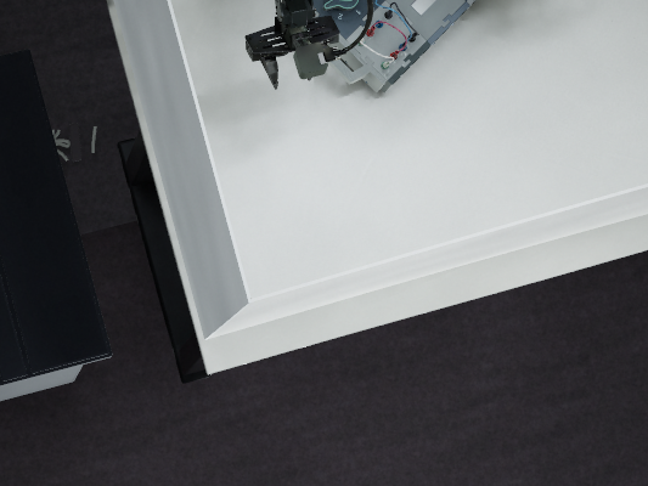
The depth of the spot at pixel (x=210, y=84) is 4.65 m.
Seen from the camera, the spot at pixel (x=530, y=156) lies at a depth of 4.71 m.
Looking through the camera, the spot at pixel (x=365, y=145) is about 4.67 m away.
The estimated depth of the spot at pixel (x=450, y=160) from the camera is 4.69 m.
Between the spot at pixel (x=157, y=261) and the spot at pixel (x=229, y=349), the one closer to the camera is the spot at pixel (x=229, y=349).
